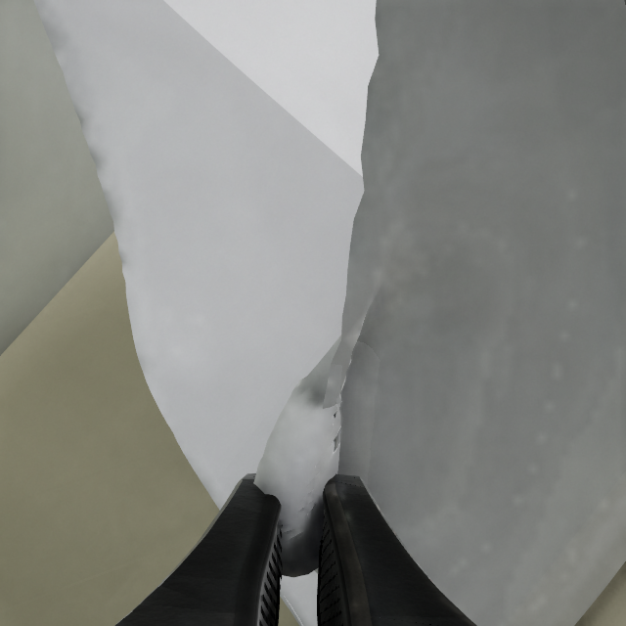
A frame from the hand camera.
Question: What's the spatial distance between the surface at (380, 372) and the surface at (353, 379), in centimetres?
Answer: 0.5

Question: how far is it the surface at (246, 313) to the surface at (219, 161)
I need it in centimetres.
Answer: 5.5

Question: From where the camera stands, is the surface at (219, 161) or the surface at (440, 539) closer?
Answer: surface at (440, 539)

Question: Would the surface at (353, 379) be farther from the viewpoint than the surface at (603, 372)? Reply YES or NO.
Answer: NO

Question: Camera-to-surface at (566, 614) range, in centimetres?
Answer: 28.5

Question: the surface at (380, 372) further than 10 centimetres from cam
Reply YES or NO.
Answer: YES

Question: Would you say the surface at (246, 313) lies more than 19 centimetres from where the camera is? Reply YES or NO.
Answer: YES

